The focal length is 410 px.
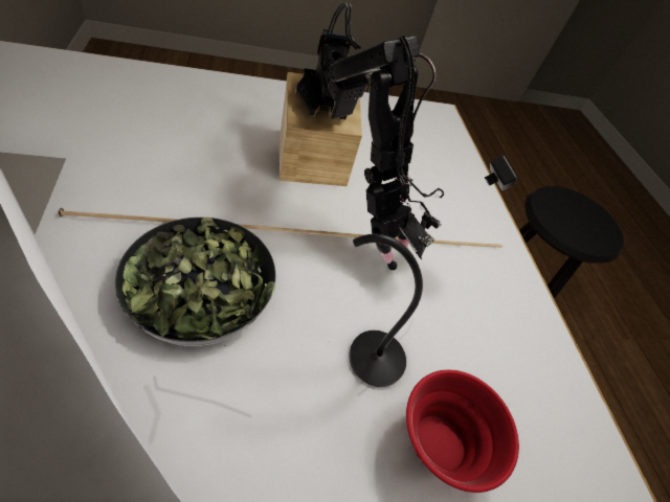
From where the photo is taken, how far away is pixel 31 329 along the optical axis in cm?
51.6

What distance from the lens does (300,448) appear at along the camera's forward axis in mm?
493

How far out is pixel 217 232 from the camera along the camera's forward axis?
0.658m

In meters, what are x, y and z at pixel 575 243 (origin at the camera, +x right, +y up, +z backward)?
(0.752, 0.025, -1.270)

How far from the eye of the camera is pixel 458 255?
0.756m

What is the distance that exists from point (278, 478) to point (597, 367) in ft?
5.138

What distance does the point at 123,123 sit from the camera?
798 millimetres

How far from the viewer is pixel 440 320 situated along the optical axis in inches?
25.78

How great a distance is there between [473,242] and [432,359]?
28.3 centimetres

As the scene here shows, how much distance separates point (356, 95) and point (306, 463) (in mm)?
518

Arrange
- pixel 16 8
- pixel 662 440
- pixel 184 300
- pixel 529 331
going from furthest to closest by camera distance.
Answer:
pixel 16 8 → pixel 662 440 → pixel 529 331 → pixel 184 300

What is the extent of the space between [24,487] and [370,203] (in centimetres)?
52.4

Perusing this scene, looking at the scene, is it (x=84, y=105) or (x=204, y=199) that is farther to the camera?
(x=84, y=105)

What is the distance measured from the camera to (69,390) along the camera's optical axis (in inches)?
18.94

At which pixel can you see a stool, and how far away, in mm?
(562, 214), 1347 mm

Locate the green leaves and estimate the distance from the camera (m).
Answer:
(141, 266), 0.599 m

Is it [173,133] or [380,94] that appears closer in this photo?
[380,94]

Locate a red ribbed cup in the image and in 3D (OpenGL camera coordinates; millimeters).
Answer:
(446, 417), at (151, -226, -550)

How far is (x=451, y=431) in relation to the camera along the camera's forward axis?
21.32 inches

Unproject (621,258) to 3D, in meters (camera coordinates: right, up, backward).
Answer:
(1.435, -0.039, -2.034)
